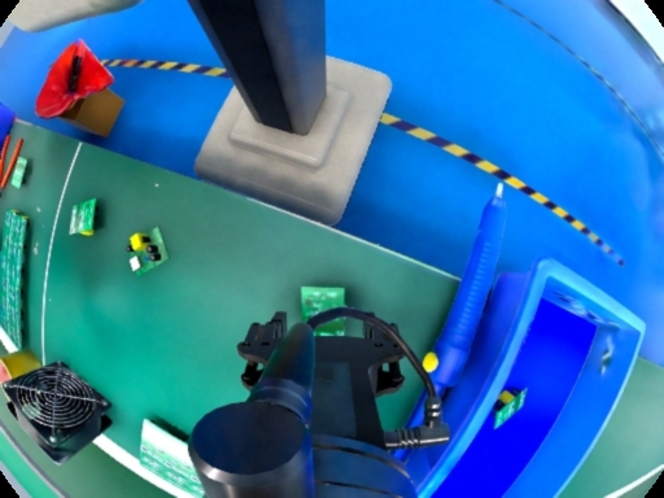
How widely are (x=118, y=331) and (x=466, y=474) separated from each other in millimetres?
456

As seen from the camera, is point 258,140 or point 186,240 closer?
point 186,240

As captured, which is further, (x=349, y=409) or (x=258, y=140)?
(x=258, y=140)

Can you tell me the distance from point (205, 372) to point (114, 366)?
0.443ft

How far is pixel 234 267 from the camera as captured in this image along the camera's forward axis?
24.0cm

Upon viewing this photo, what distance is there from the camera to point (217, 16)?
10.82 inches

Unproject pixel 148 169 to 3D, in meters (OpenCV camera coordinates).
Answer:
(-0.196, -0.085, 0.240)

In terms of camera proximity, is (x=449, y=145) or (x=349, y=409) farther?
(x=449, y=145)

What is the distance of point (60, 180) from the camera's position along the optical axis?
0.239m

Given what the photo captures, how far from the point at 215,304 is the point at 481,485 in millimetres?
415

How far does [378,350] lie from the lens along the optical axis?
0.131m

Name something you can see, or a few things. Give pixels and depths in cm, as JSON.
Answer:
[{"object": "blue desoldering pump", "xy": [458, 333], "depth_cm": 21.0}, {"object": "circuit board", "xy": [153, 247], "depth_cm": 22.9}, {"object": "black fan", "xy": [82, 427], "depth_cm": 17.0}]

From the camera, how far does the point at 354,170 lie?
75.6cm

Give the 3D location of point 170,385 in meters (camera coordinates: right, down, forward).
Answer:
(-0.176, 0.149, 0.238)

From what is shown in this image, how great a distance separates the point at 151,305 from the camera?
0.783 ft

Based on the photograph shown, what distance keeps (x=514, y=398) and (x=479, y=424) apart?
97 millimetres

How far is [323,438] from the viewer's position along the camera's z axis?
0.166 feet

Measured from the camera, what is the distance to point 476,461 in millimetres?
236
